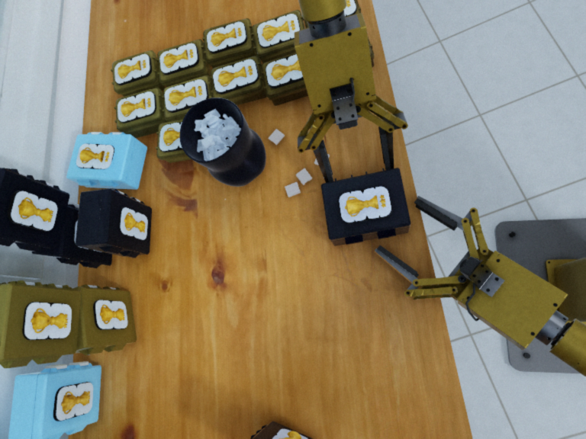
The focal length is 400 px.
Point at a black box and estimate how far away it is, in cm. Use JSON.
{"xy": [117, 225], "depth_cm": 63.2}
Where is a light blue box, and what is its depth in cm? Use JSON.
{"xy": [121, 171], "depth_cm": 70.4}
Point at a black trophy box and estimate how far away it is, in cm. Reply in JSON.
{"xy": [346, 212], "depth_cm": 59.1}
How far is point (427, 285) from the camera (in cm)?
54.9
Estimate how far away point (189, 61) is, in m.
0.734
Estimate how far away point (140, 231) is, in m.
0.686
